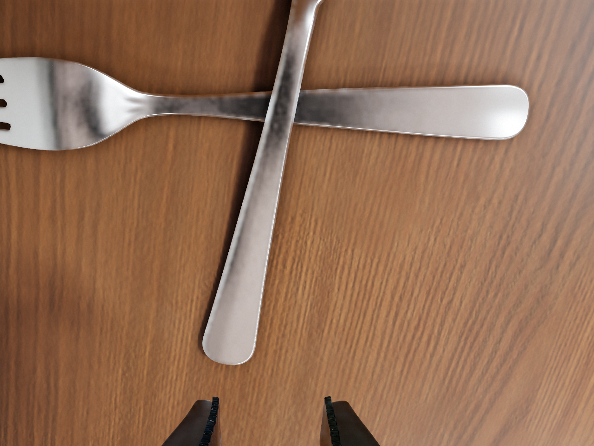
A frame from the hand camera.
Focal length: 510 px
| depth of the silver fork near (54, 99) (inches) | 5.8 |
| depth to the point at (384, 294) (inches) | 7.3 |
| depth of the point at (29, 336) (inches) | 7.5 |
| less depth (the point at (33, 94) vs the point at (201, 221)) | point at (33, 94) |
